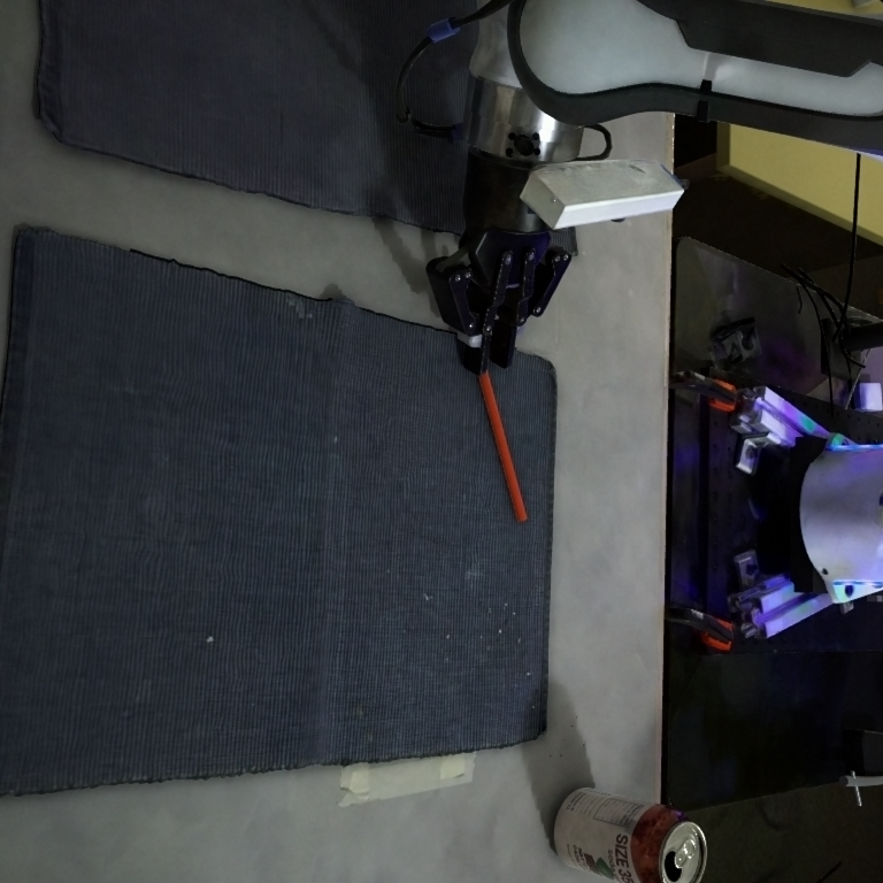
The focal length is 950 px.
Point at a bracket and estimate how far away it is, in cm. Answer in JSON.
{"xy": [734, 343], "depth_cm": 105.0}
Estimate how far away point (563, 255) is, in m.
0.766
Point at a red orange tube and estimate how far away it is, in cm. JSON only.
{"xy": [494, 425], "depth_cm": 78.7}
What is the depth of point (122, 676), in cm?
57.7
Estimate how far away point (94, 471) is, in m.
0.577
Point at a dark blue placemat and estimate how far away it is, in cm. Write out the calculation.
Position in the image: (178, 497)
Endpoints: (252, 774), (268, 286)
Size in the image = sqrt((268 - 252)^2 + (774 - 286)^2) = 488 px
Real size: about 33.2 cm
Distance from the camera = focal length * real size / size in the image = 950 * 33.2 / 488 = 64.6 cm
